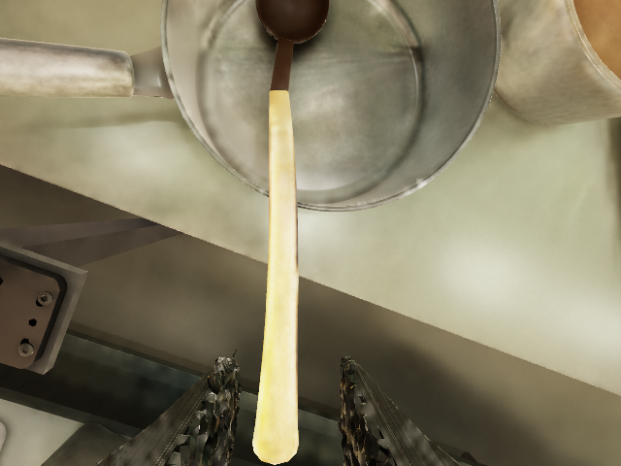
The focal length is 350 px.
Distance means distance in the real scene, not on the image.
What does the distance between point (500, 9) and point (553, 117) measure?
0.289 feet

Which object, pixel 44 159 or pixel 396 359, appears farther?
pixel 396 359

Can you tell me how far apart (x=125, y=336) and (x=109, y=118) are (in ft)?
3.167

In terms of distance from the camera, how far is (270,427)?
0.476ft

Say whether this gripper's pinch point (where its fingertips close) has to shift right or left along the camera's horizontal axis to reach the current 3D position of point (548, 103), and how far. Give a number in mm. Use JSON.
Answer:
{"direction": "right", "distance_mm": 172}

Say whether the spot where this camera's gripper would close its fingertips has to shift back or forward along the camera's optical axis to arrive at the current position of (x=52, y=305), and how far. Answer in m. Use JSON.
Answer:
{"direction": "forward", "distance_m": 0.141}

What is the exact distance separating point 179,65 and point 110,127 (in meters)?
0.089

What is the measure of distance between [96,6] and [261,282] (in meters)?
0.892

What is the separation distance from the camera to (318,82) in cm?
27.0

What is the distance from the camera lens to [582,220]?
315mm

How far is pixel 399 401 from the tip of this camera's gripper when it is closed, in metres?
1.234

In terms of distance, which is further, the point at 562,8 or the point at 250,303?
the point at 250,303

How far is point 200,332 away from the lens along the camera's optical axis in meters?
1.061

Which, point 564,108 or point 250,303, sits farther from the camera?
point 250,303

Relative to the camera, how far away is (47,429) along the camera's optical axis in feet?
1.937

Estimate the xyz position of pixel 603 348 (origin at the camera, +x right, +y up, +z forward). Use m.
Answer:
(0.260, -0.103, 0.327)

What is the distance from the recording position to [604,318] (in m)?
0.325

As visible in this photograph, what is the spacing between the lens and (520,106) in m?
0.276

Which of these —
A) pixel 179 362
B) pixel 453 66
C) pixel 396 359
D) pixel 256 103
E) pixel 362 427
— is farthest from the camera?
pixel 396 359

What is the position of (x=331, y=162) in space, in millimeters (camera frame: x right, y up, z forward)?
(16, 55, 276)

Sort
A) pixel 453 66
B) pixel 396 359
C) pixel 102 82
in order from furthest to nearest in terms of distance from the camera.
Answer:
pixel 396 359, pixel 453 66, pixel 102 82

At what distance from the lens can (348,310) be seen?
112.7cm

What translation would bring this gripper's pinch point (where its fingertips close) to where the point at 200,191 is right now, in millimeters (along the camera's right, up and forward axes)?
(-79, 71, 170)

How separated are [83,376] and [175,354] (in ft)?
0.795

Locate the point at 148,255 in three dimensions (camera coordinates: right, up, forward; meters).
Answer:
(-0.487, -0.069, 1.022)

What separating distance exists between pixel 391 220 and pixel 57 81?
0.782 ft

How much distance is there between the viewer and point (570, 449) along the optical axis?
128.3cm
